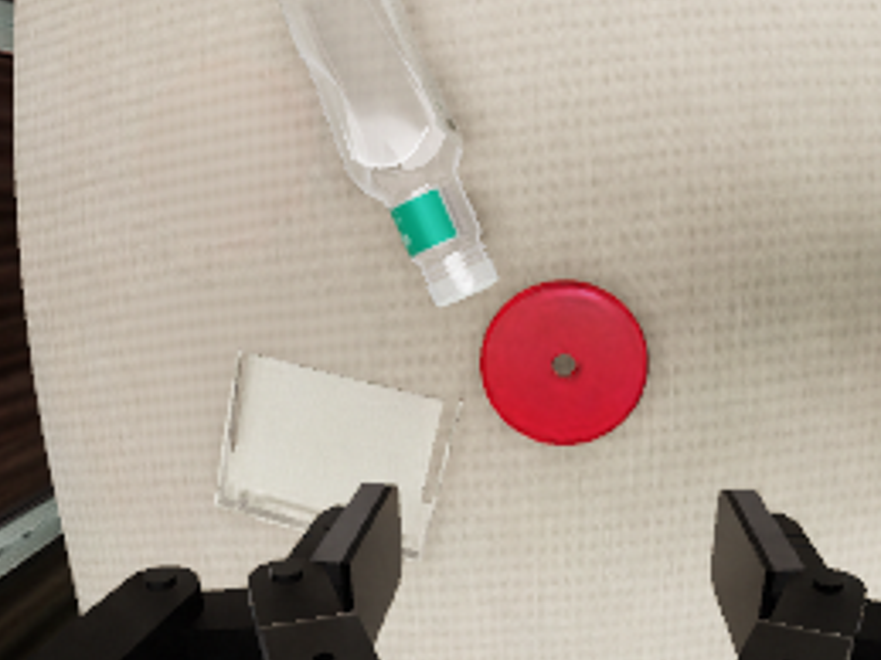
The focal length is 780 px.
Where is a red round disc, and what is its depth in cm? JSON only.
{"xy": [518, 365], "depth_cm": 44.1}
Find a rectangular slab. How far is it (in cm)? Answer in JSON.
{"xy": [311, 447], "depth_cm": 46.6}
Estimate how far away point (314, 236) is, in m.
0.448
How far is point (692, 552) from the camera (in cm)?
46.4
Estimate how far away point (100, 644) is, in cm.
8.4
